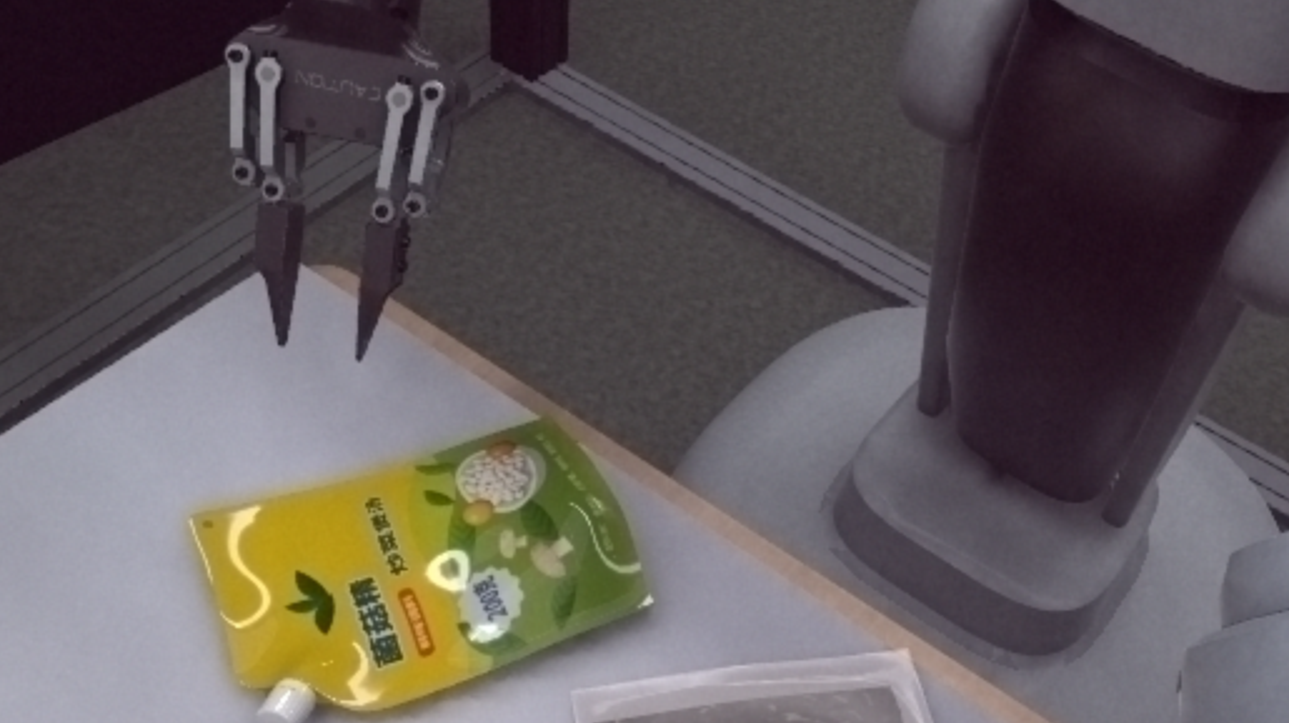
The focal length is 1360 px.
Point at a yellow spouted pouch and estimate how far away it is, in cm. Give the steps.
Location: (439, 534)
Edge pixels: (225, 628), (625, 518)
Apparent size = √((625 − 225)² + (628 − 518)²) = 415 px
Real size ≈ 20.5 cm
Distance = focal length × real size ÷ apparent size = 1360 × 20.5 ÷ 415 = 67.2 cm
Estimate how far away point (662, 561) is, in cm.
74.0
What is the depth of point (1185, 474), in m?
1.29
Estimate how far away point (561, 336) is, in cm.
166.9
